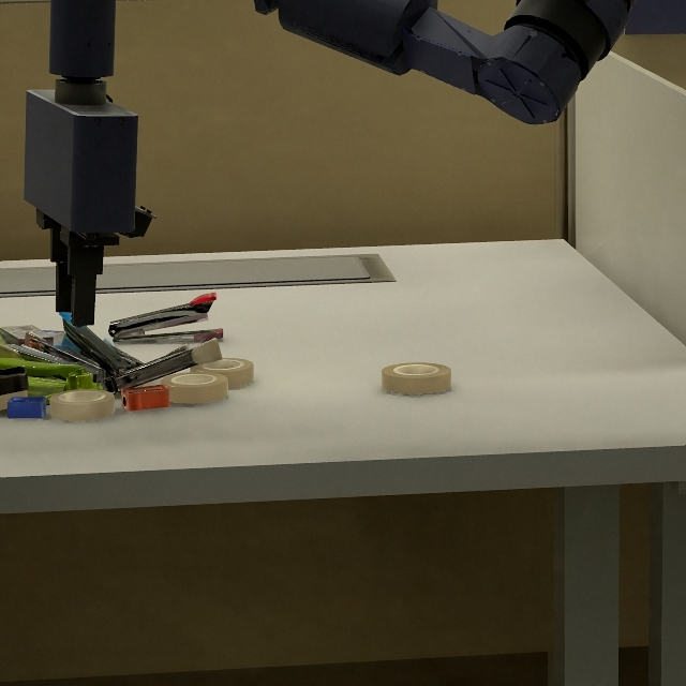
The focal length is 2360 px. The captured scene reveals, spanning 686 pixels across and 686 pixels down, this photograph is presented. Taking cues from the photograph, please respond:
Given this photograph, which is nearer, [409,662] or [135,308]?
[135,308]

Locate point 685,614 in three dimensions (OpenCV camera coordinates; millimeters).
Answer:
(313, 248, 2150)

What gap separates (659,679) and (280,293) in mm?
498

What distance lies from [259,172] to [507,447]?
0.825 metres

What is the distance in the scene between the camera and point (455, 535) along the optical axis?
2471 millimetres

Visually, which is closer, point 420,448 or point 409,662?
point 420,448

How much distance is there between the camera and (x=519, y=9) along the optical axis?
5.197 ft

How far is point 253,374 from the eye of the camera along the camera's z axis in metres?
1.804

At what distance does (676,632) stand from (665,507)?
12.1 cm

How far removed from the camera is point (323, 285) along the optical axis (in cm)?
217.3

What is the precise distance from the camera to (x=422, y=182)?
2.387 meters

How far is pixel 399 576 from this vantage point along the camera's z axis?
2.474 m

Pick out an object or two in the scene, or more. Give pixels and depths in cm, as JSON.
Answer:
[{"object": "stapler", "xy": [130, 379], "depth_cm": 176.5}, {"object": "blue sharpener", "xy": [28, 404], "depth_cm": 170.4}, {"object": "black sharpener", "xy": [18, 378], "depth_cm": 171.8}, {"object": "red sharpener", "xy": [146, 397], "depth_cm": 172.2}, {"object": "tape roll", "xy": [104, 403], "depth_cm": 170.1}]

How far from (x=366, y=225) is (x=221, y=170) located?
157 millimetres

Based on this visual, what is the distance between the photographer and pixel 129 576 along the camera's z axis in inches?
96.16

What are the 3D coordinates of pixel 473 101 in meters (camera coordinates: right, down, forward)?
(0.131, -0.244, 2.374)

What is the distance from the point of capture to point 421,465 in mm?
1582

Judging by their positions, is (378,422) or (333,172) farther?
(333,172)
